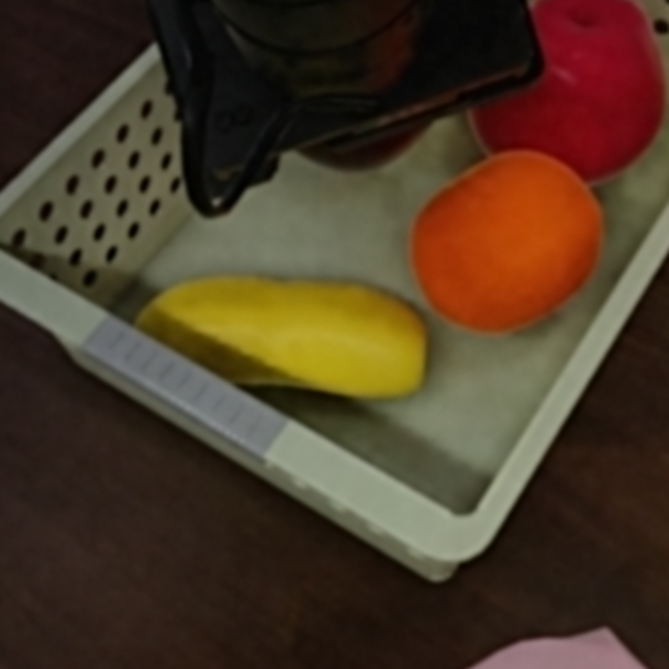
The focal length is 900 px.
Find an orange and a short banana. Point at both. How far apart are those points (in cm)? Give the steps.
Orange: pixel (506, 280), depth ≈ 32.3 cm
Short banana: pixel (342, 348), depth ≈ 33.8 cm
Difference in the image plane ≈ 6.2 cm
Depth difference = 33.8 - 32.3 = 1.5 cm
Distance = sqrt(difference in the image plane^2 + depth difference^2) = sqrt(6.2^2 + 1.5^2) = 6.4 cm
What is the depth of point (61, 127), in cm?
45.8
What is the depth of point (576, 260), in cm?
32.6
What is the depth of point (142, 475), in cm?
36.2
